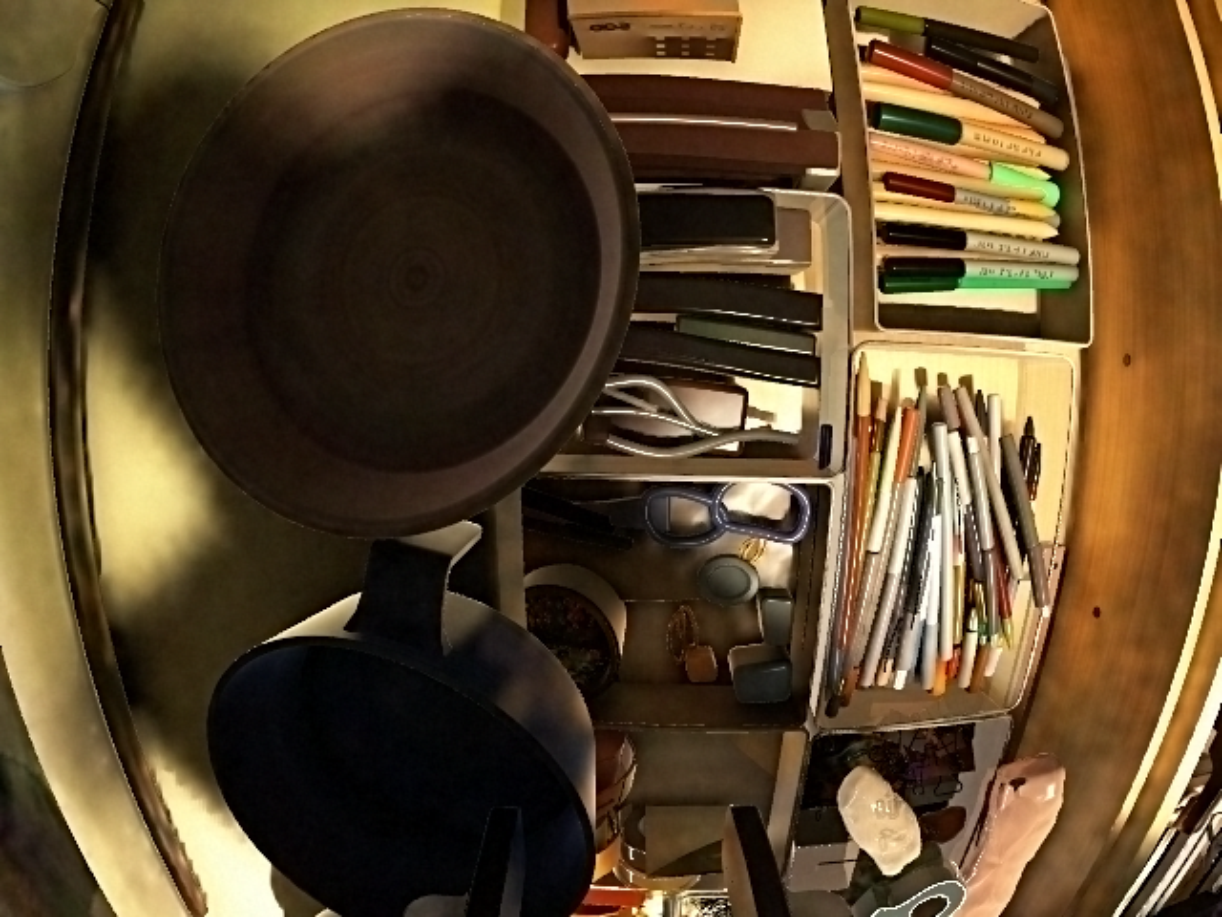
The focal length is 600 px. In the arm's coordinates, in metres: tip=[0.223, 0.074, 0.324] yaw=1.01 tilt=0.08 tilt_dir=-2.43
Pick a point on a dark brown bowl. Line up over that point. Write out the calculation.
Dark brown bowl: at (417, 213)
Spot straight below the gripper: (647, 543)
Offset right in the image ~ -0.058 m
Offset up in the image ~ 0.147 m
Image right, in the arm's axes = (cos(yaw), sin(yaw)) = (cos(1.01), sin(1.01)) = (0.532, 0.847)
Image up, in the arm's axes = (-sin(yaw), cos(yaw)) = (-0.847, 0.532)
Move = offset right * image right + offset up * image up = -0.058 * (0.532, 0.847) + 0.147 * (-0.847, 0.532) = (-0.155, 0.029) m
Goal = tip + move = (0.223, 0.074) + (-0.155, 0.029) = (0.068, 0.103) m
Distance to move = sqrt((-0.155)**2 + 0.029**2) = 0.158 m
Already lined up (within 0.02 m)? 0.158 >= 0.02, so no
